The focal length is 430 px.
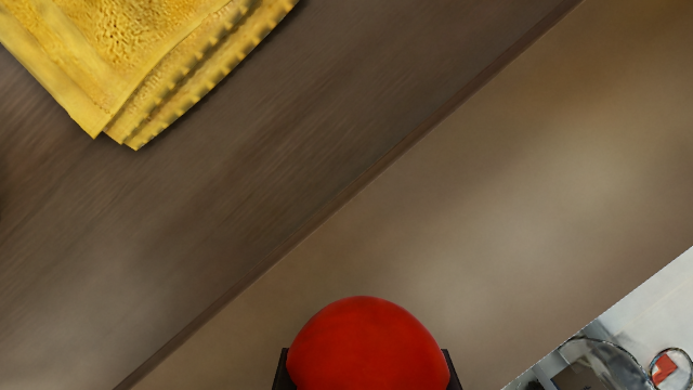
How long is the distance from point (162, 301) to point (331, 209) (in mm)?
209

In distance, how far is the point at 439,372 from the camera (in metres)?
0.121

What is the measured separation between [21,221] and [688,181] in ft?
1.321

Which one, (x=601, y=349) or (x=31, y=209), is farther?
(x=601, y=349)

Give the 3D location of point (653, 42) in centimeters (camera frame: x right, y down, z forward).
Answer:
(13.1, -6.5, 18.4)

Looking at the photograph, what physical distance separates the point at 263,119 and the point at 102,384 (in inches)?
10.04

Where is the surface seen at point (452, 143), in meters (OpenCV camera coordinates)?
(0.045, -0.022, 0.185)

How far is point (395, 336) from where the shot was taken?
12.0 centimetres

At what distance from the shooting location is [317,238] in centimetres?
19.1

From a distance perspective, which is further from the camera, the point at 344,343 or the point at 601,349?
the point at 601,349

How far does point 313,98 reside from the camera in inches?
11.69

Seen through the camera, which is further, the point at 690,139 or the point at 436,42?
the point at 436,42

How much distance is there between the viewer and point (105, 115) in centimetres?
26.5

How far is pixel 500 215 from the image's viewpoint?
0.202m

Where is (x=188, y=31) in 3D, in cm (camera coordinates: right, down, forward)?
(-9.5, -9.8, 25.9)

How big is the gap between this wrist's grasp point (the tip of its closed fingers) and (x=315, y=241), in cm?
6.2

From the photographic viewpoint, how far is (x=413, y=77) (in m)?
0.302

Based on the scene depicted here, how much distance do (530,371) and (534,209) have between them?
4.626ft

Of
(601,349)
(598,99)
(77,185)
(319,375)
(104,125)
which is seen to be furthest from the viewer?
(601,349)

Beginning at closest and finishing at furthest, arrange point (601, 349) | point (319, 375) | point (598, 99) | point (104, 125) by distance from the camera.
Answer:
point (319, 375) < point (598, 99) < point (104, 125) < point (601, 349)

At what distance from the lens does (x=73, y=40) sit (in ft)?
0.817

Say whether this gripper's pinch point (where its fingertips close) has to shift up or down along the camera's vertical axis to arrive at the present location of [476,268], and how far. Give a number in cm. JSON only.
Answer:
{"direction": "up", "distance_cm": 2.4}

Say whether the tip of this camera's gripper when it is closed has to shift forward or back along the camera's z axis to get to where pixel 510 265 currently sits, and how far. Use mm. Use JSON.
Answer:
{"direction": "forward", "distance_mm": 66}

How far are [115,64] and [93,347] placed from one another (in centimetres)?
22.2

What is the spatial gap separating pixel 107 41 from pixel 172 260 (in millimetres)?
157

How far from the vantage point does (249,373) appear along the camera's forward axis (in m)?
0.210

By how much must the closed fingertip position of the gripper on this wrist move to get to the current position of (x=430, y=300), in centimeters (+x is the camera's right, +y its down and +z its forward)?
(3.6, -0.8, 6.6)
